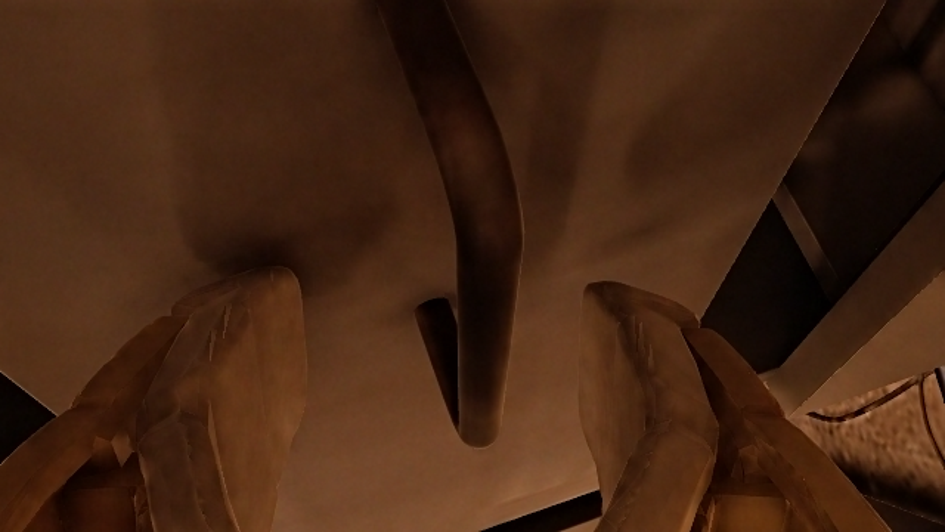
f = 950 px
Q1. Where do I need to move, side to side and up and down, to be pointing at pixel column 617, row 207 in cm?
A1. Just 3.1 centimeters to the right and 1.2 centimeters up.

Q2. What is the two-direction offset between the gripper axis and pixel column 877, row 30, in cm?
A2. The in-plane displacement from the gripper axis to pixel column 877, row 30 amounts to 20.1 centimeters to the right and 2.5 centimeters down.

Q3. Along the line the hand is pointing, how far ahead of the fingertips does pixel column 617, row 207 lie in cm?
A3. Approx. 2.3 centimeters.

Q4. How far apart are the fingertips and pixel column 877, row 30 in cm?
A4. Something like 38.7 centimeters.

